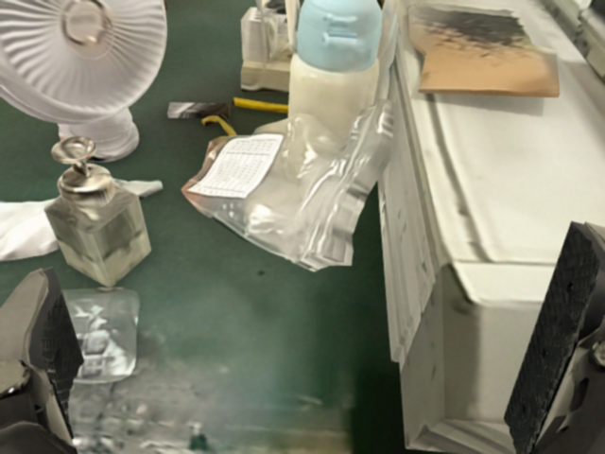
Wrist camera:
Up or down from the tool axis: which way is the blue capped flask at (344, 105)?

down

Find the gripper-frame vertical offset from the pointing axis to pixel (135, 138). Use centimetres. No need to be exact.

10 cm down

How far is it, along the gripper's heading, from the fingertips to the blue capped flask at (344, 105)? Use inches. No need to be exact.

12 in

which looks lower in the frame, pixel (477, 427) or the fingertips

pixel (477, 427)

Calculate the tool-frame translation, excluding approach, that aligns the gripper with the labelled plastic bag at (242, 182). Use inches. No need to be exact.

2 in left; 4 in down

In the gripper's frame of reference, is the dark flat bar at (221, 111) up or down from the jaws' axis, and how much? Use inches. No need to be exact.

4 in down

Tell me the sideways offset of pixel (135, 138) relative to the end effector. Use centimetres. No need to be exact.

17 cm left

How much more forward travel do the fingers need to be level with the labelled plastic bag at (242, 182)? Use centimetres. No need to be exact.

25 cm

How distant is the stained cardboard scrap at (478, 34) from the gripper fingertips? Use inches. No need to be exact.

13 in

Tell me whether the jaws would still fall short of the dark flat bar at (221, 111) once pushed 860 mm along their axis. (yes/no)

no

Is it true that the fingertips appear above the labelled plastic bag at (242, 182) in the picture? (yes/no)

no

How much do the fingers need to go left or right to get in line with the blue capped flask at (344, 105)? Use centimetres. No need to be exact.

4 cm right

